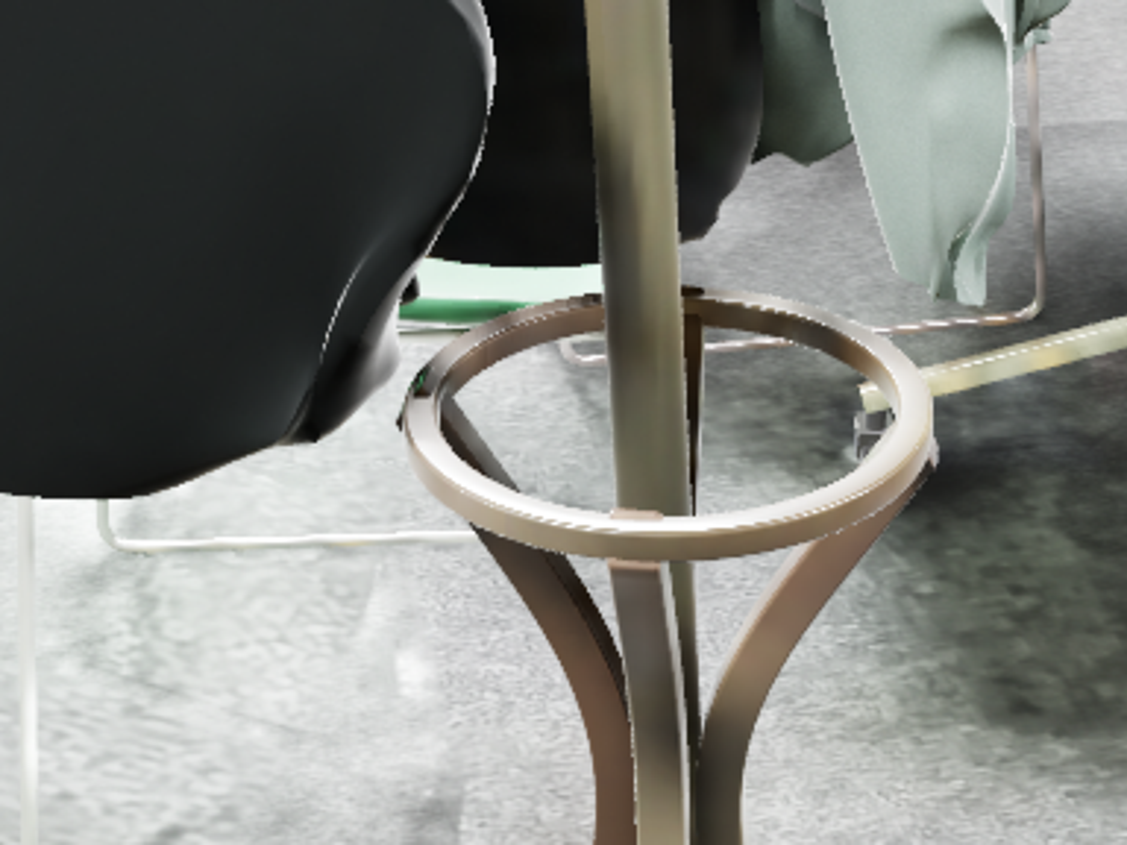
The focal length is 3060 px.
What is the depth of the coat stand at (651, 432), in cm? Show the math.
Actual span ≈ 25.5 cm
Edges: (452, 341), (879, 536)
Apparent span = √((879 − 452)² + (536 − 341)²) = 469 px
Depth = focal length × actual span / apparent span = 3060 × 25.5 / 469 = 166.4 cm
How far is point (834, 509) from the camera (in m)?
1.506
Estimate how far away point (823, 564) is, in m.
1.622
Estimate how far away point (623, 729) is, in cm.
168.4
